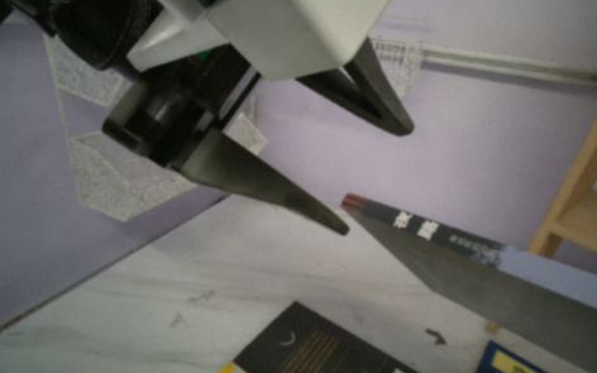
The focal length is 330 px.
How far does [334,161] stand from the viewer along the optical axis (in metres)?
0.830

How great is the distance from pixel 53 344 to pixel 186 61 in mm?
487

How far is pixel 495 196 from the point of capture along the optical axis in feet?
2.278

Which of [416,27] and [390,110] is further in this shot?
[416,27]

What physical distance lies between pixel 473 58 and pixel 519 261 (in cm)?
59.0

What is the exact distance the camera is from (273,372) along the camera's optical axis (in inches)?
15.61

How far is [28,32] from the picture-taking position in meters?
0.415

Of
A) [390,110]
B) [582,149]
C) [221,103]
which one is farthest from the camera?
[582,149]

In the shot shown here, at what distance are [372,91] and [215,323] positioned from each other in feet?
1.468

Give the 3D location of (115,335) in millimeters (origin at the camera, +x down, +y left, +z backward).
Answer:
(204, 250, -452)

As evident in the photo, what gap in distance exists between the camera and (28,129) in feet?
1.475

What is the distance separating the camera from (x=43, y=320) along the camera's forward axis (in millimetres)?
459

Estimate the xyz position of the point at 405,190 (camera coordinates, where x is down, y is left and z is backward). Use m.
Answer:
(0.009, -0.246, -0.774)

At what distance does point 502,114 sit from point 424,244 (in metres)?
0.589

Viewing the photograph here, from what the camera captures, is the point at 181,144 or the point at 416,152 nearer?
the point at 181,144

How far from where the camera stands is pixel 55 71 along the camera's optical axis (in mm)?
422

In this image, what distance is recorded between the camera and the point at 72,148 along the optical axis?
471 millimetres
